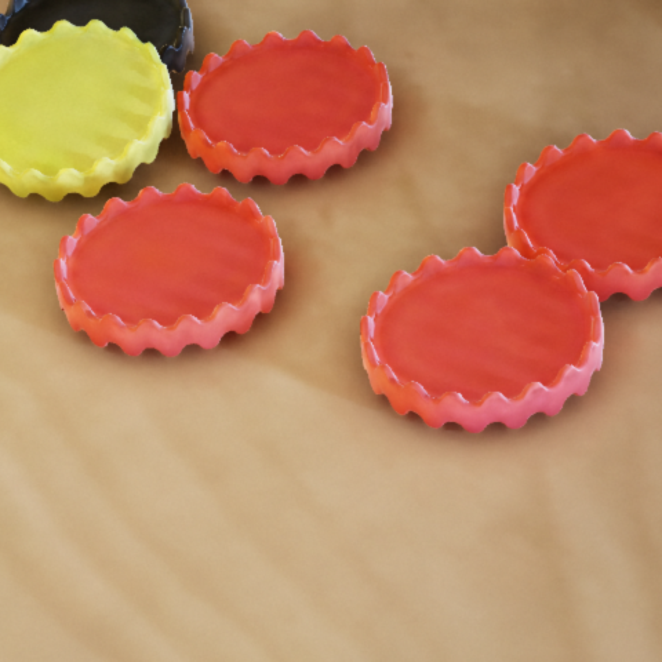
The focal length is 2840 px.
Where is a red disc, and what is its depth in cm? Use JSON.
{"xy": [283, 109], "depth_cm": 42.4}
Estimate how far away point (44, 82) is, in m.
0.431
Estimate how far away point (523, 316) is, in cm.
38.0
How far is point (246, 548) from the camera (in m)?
0.359
